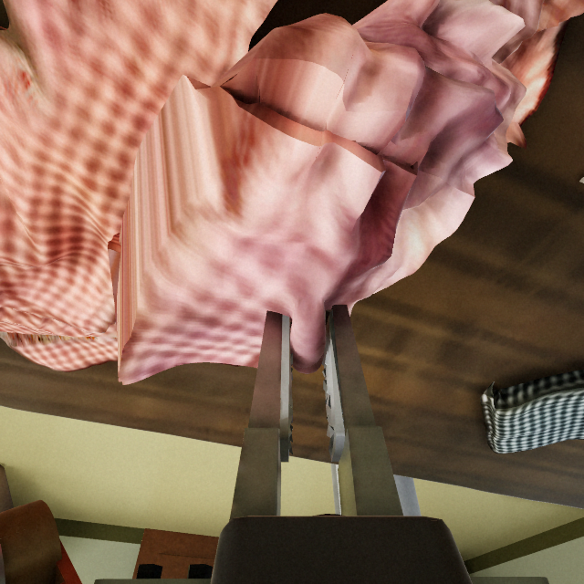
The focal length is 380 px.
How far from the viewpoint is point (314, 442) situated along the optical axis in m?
0.448

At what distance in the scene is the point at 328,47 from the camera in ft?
0.277

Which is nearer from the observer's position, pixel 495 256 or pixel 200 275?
pixel 200 275

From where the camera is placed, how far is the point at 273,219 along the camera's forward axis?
0.299 ft

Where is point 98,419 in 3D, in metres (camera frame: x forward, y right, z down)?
(0.413, -0.211, 0.139)

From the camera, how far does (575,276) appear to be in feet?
0.908

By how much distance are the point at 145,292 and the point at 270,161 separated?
0.052 m

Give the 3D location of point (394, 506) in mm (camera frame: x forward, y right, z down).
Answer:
(69, 19, 39)

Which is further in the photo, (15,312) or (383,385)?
(383,385)

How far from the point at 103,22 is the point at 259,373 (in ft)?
0.451

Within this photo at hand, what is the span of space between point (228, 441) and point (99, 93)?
15.43 inches

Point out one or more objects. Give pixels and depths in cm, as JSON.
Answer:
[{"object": "pink checked towel", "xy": [206, 247], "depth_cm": 9.9}, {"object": "folded checked towel", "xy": [540, 410], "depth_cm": 36.0}]

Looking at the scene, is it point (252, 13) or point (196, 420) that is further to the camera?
point (196, 420)

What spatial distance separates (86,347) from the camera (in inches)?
12.04

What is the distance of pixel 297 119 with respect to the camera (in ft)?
0.335

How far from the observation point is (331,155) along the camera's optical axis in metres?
0.094

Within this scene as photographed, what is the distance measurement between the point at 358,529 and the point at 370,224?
77mm

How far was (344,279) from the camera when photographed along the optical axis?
10.2 centimetres
